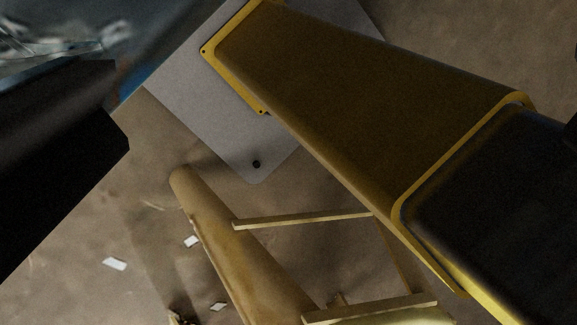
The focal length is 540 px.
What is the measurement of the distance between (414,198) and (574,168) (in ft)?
0.414

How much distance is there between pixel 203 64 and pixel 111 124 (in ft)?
3.282

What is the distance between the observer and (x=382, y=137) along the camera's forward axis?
52.6cm

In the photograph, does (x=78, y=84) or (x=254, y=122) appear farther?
(x=254, y=122)

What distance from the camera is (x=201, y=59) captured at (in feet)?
3.553

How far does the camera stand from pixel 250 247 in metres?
0.926

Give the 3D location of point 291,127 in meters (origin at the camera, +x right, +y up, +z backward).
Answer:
(0.004, 0.044, -0.684)

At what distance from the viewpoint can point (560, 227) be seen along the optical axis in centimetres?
35.5

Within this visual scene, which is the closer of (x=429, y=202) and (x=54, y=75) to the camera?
(x=54, y=75)

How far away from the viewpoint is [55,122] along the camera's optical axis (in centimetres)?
9.0

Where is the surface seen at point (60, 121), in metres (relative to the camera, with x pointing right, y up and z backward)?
(-0.039, 0.007, -0.093)

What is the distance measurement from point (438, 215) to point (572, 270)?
114mm

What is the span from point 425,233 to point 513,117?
12.1 cm

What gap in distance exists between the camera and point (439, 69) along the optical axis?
539 millimetres

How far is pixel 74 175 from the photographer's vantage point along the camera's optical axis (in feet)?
0.312

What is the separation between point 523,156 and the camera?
0.413 meters

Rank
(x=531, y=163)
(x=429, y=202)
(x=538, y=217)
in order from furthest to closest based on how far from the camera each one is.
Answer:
1. (x=429, y=202)
2. (x=531, y=163)
3. (x=538, y=217)
